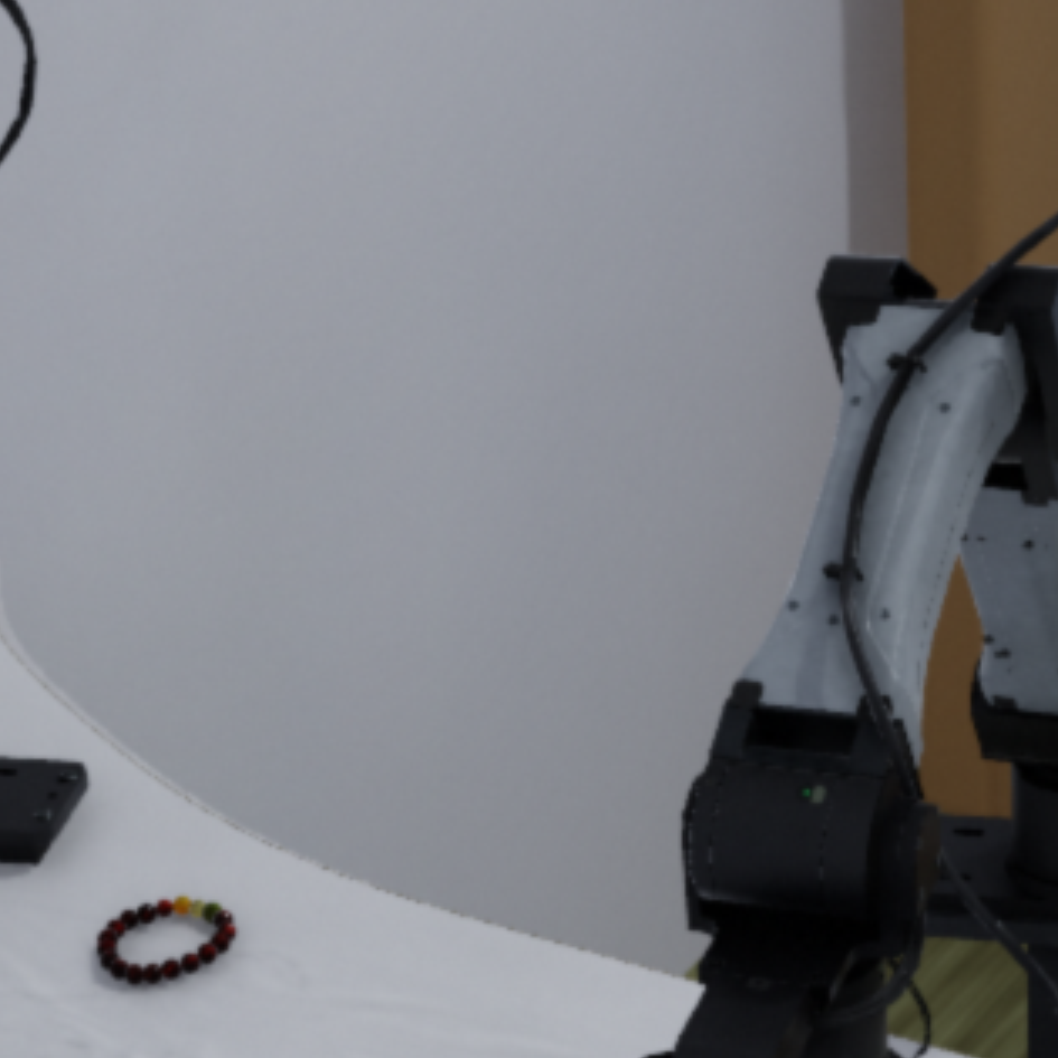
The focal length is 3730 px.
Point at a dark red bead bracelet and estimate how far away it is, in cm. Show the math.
Pixel: (172, 965)
Opposite edges: (97, 954), (234, 926)
Size in pixels = √((234 − 97)² + (954 − 926)²) = 140 px
Physical size ≈ 7.0 cm
Depth = focal length × physical size ÷ size in pixels = 3730 × 7.0 ÷ 140 = 186.5 cm
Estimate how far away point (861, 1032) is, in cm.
137.3
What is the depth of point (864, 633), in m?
1.347
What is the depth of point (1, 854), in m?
1.965
